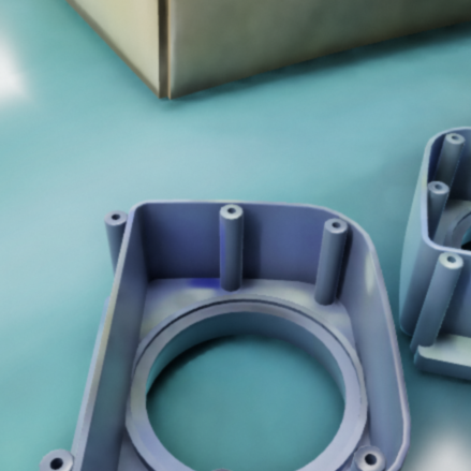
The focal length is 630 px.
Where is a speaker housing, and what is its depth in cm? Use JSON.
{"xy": [235, 265], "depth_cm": 16.5}
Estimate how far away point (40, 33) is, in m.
0.30
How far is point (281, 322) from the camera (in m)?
0.16
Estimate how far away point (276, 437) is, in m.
0.15
